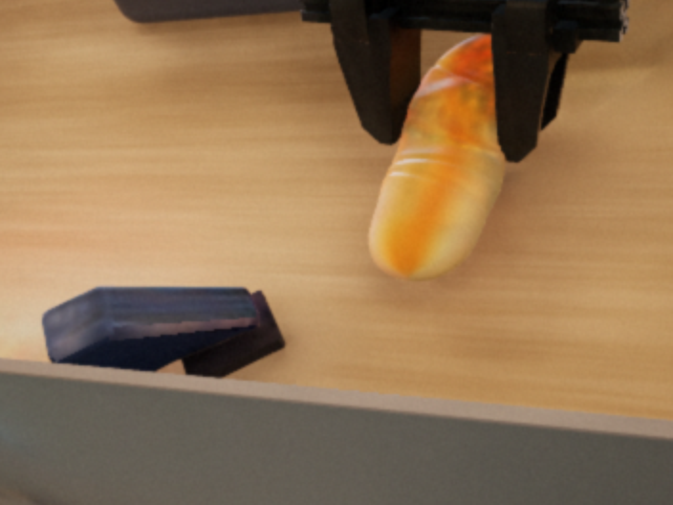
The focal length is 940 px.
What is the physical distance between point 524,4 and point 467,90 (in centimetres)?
4.2

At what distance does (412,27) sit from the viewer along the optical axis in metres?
0.284

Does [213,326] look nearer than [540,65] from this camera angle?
No

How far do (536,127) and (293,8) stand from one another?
0.176 metres

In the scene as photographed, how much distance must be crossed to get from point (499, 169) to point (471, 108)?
2.3 centimetres

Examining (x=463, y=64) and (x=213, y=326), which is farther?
(x=463, y=64)

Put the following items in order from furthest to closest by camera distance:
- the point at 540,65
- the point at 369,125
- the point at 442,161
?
the point at 369,125
the point at 442,161
the point at 540,65

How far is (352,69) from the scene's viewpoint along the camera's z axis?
0.293 meters

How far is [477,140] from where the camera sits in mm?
286

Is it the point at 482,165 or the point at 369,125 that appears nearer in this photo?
the point at 482,165

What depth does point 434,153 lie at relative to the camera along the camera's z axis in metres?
0.286

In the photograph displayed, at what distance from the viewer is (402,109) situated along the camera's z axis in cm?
30.4

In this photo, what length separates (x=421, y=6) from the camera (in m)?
0.278

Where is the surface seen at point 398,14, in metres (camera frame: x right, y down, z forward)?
(0.019, -0.072, 0.283)

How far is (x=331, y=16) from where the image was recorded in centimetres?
28.4

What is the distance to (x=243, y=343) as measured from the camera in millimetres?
297

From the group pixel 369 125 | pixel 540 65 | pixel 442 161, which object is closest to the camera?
pixel 540 65

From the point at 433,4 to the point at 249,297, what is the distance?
0.349 feet

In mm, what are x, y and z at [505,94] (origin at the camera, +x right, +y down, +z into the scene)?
(49, -46, 272)

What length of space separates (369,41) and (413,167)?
1.59 inches

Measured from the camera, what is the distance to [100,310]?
274 millimetres

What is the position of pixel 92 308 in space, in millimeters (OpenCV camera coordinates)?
(-72, 17, 275)

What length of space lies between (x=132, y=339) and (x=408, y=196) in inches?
3.60
